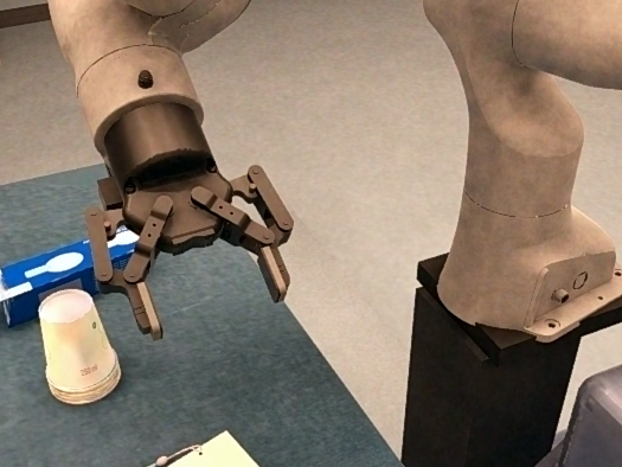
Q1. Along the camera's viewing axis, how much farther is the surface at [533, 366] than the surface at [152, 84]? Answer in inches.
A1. 12.8 in

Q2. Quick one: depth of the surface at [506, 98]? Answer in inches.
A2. 29.6 in

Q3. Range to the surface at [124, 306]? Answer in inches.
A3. 36.7 in

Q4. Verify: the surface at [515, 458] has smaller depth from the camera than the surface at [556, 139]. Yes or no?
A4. No

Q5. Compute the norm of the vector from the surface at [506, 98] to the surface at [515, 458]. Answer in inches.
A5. 19.2 in

